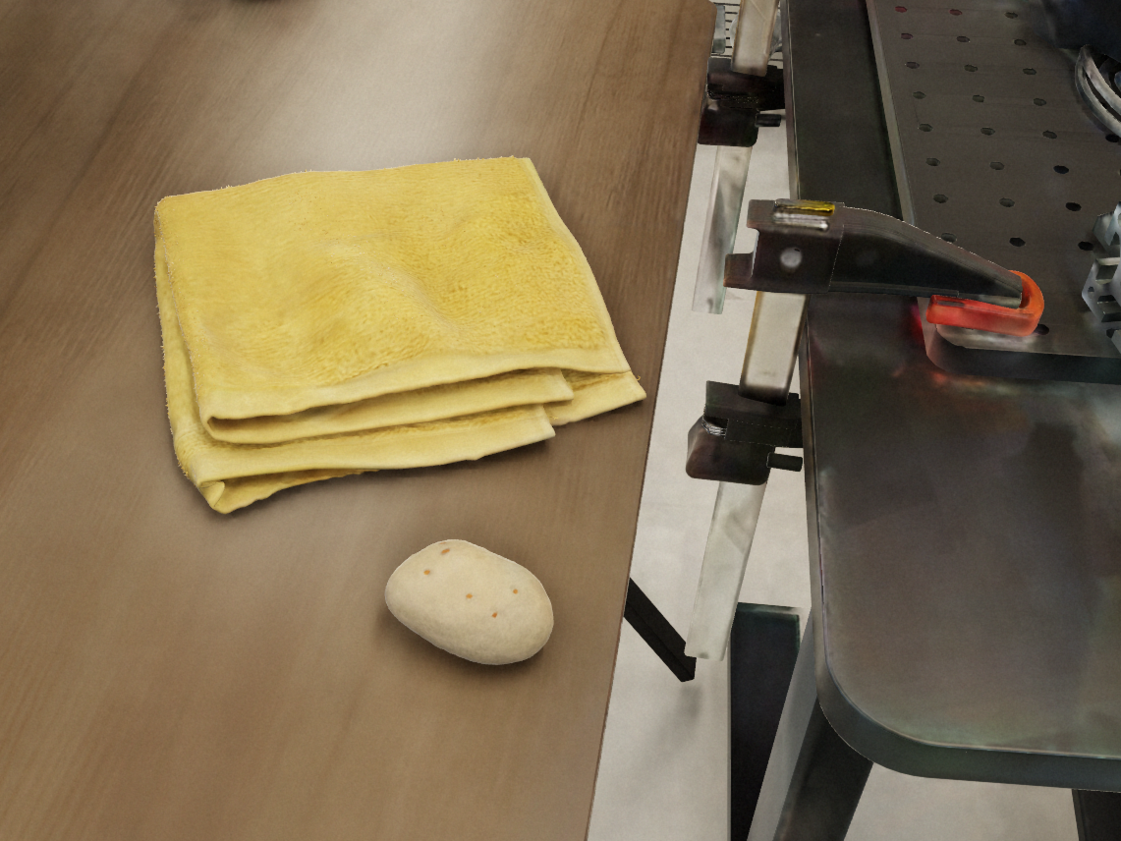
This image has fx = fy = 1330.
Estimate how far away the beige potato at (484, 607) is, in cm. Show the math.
Real size ≈ 5.6 cm
Opposite edges: (396, 568), (549, 637)
Apparent size = √((549 − 396)² + (637 − 568)²) = 168 px
Distance = focal length × real size ÷ apparent size = 1330 × 5.6 ÷ 168 = 44.3 cm
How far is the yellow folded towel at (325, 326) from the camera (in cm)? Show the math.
Real size ≈ 18.4 cm
Opposite edges: (165, 361), (591, 270)
Apparent size = √((591 − 165)² + (361 − 270)²) = 436 px
Distance = focal length × real size ÷ apparent size = 1330 × 18.4 ÷ 436 = 56.1 cm
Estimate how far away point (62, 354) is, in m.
0.565
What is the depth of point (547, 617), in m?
0.445
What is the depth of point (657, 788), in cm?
122.3
